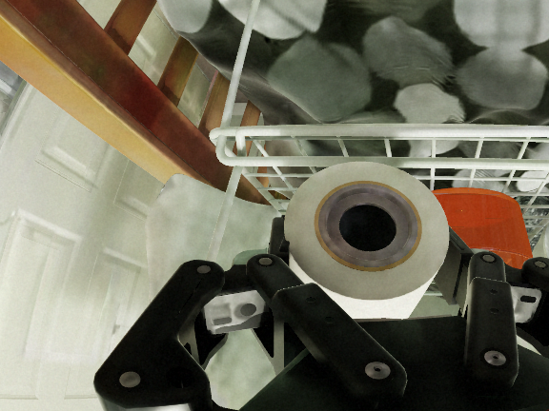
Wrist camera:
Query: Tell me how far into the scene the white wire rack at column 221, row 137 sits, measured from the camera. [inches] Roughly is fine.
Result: Around 10 in.
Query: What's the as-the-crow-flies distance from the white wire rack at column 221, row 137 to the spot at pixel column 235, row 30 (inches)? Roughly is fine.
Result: My estimate is 6 in.
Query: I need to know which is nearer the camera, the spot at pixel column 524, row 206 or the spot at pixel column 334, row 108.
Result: That's the spot at pixel column 524, row 206.
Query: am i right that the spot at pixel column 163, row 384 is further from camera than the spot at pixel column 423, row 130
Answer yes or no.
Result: No.
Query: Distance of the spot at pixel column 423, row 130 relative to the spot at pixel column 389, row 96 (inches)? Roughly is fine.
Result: 9 in
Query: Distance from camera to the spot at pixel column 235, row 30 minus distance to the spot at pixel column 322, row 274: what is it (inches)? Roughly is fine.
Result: I'd say 8 in.
